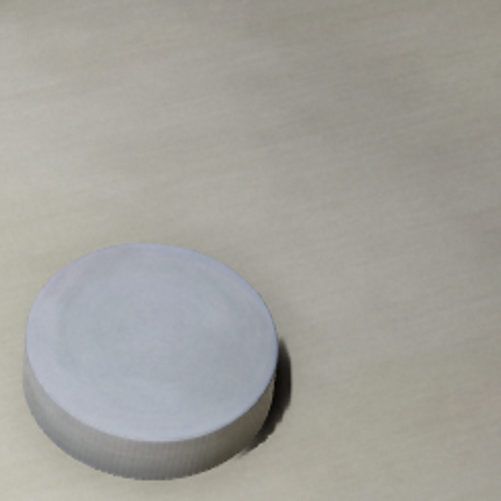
Question: What depth does the camera see the white cap at 188,368 at?
A: 24.5 inches
B: 3.4 inches
C: 12.7 inches
D: 6.6 inches
Answer: C

Question: Grasp planning: width of the white cap at 188,368?
A: 1.6 inches
B: 0.8 inches
Answer: A

